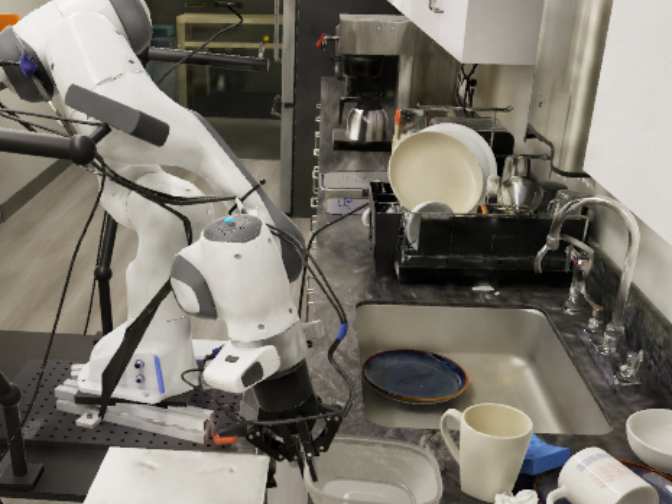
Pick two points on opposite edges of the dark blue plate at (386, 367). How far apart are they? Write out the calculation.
Physical size ≈ 21.5 cm
Edge pixels: (364, 376), (468, 376)
Apparent size = 468 − 364 = 104 px
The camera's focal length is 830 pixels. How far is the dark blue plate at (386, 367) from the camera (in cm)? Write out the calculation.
Distance = focal length × physical size ÷ apparent size = 830 × 21.5 ÷ 104 = 171.6 cm
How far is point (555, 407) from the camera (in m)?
1.610
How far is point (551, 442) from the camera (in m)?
1.266
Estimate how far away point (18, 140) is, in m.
0.890
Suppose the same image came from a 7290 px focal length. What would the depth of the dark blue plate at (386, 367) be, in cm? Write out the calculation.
Distance = focal length × physical size ÷ apparent size = 7290 × 21.5 ÷ 104 = 1507.1 cm
